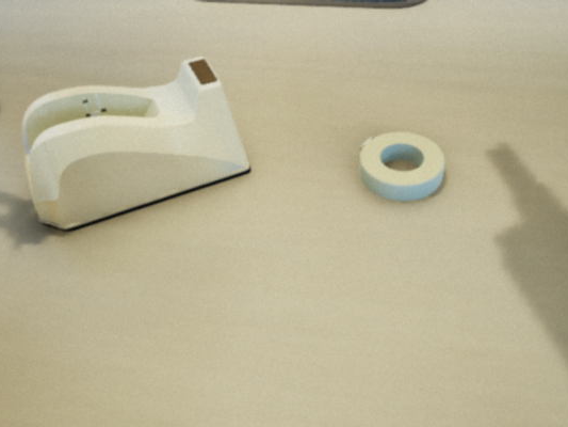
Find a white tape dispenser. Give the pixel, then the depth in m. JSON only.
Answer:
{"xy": [192, 139], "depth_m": 0.356}

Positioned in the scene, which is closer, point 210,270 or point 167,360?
point 167,360

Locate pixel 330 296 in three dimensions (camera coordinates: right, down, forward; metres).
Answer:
(0.022, 0.039, 0.316)

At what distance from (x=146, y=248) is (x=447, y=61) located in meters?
0.248

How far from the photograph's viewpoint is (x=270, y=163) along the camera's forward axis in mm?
389

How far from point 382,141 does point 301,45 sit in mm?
140

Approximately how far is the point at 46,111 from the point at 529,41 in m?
0.330

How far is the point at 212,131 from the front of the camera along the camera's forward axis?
361 millimetres

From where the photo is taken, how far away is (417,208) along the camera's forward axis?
356 millimetres

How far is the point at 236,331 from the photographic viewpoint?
305 mm

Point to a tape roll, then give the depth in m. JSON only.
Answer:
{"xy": [386, 148], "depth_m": 0.376}

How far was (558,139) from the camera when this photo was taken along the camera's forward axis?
1.286 feet

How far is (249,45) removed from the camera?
0.488 meters

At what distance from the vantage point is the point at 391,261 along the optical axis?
1.083 ft

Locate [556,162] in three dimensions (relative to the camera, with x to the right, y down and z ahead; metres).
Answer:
(0.155, -0.029, 0.377)

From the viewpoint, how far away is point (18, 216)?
1.207ft

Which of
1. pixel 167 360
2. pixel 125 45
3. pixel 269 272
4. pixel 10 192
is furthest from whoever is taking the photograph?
pixel 125 45

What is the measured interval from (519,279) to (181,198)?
0.182 meters

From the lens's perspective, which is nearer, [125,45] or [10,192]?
[10,192]
